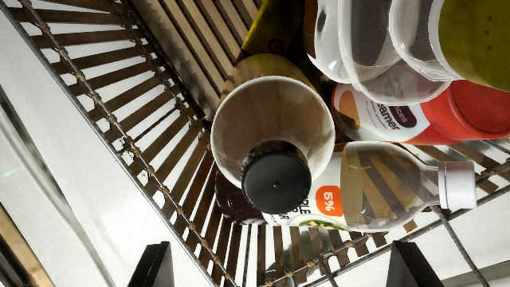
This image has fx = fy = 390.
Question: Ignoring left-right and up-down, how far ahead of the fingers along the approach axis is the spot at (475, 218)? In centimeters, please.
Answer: 24.2

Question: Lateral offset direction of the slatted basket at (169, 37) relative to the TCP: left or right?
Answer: left

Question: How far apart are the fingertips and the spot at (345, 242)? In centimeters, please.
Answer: 19.3

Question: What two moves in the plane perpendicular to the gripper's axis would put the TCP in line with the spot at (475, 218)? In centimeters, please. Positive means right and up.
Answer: (21.5, -13.2)

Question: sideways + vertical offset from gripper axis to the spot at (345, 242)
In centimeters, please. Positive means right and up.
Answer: (6.2, -10.0)

